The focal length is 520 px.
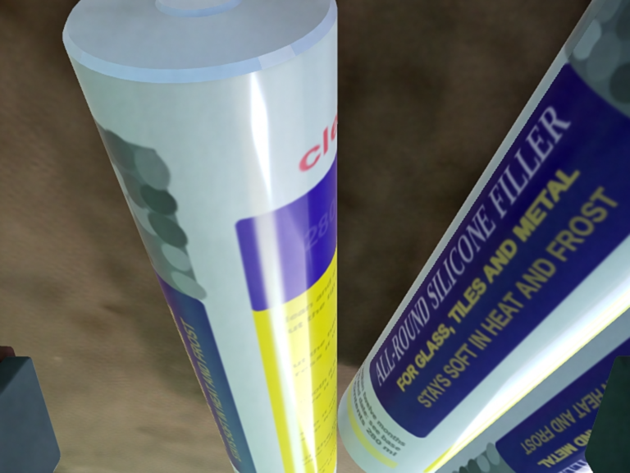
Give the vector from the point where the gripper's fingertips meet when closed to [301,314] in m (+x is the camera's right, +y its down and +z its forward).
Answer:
(-0.004, 0.001, 0.040)

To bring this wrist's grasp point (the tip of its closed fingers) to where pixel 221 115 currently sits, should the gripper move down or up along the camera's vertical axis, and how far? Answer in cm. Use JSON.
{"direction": "up", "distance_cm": 3.7}

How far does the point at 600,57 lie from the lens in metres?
0.092

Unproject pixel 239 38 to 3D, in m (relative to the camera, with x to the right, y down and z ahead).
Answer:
(-0.012, -0.031, 0.080)

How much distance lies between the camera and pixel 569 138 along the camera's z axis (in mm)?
99

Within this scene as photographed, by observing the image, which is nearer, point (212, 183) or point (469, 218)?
point (212, 183)

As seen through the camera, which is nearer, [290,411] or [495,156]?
[495,156]

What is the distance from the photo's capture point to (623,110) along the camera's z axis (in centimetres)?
9.0

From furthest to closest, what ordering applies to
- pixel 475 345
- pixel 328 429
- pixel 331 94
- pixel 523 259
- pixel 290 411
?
pixel 328 429
pixel 290 411
pixel 475 345
pixel 523 259
pixel 331 94

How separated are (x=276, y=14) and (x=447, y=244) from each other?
7.9cm

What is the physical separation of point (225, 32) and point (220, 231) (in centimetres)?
3.5

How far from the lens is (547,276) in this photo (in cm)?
11.3

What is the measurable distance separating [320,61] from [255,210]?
0.029 m

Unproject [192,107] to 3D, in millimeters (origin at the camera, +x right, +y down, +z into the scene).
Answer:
(-18, -19, 78)

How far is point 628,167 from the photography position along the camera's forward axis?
9.3 centimetres

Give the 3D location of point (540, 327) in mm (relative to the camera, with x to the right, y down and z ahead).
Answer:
(53, 22, 123)

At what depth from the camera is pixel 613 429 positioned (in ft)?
0.229

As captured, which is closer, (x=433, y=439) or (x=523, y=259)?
(x=523, y=259)

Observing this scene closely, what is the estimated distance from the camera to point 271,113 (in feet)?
0.271

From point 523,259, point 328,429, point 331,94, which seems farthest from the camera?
point 328,429

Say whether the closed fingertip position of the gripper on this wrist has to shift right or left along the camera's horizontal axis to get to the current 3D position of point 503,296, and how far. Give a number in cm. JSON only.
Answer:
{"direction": "right", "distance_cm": 4.4}

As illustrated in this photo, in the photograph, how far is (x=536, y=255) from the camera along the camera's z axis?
0.369ft

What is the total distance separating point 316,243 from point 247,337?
0.099ft

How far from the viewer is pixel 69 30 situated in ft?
0.276

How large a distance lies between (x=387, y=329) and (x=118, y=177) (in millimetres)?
107

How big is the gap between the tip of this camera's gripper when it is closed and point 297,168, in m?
0.032

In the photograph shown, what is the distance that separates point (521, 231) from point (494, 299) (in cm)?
2.0
